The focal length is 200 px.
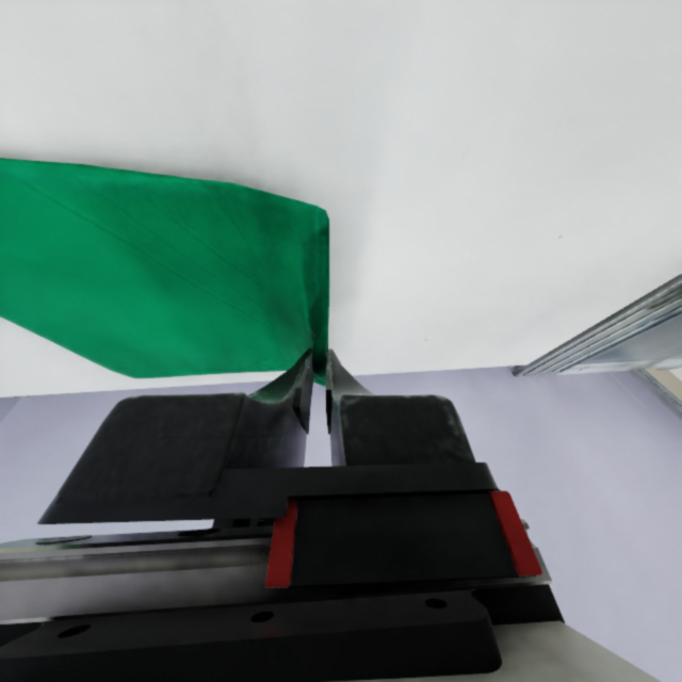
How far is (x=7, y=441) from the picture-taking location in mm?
228

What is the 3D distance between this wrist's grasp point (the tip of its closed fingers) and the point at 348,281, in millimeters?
56

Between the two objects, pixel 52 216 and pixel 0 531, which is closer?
pixel 52 216

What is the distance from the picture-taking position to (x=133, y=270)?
11.8 cm

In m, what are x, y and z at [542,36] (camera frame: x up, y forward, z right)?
(0.116, 0.077, 0.077)

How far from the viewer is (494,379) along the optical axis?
1.221ft

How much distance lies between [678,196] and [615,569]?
38.4 centimetres

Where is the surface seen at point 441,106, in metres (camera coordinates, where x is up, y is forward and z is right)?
(0.103, 0.088, 0.044)

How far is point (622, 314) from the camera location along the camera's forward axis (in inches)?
9.88

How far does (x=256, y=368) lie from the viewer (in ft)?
0.730

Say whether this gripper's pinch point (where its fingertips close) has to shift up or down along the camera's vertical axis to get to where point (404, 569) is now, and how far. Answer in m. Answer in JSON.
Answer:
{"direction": "down", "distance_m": 0.021}

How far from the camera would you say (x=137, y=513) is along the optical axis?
2.5cm

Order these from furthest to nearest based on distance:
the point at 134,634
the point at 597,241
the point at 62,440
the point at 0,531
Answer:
the point at 62,440, the point at 0,531, the point at 597,241, the point at 134,634

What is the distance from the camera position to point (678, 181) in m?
0.128

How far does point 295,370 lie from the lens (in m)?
0.099

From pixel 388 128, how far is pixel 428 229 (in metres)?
0.059

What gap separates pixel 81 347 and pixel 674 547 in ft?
2.241

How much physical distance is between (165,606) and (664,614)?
1.603ft

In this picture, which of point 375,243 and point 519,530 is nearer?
point 519,530

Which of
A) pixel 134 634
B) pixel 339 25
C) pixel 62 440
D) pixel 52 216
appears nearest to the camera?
pixel 134 634

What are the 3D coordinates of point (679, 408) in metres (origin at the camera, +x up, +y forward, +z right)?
(-0.126, 0.377, 0.632)

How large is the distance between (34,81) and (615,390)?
75.0 cm

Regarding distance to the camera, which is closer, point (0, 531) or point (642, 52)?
point (642, 52)

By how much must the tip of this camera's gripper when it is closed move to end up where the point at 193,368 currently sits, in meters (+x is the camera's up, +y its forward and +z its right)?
(-0.023, 0.063, -0.137)

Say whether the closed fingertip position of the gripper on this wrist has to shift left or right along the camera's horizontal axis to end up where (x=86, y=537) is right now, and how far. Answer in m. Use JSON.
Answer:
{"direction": "left", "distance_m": 0.025}

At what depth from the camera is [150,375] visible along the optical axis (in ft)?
0.680

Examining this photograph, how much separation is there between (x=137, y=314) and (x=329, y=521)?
7.51 inches
